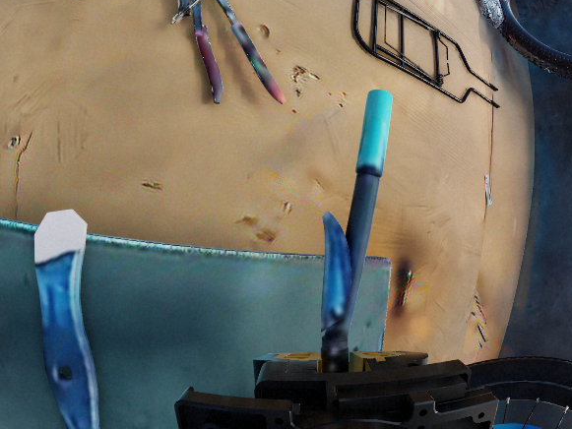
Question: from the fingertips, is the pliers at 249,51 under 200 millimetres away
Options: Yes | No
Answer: No

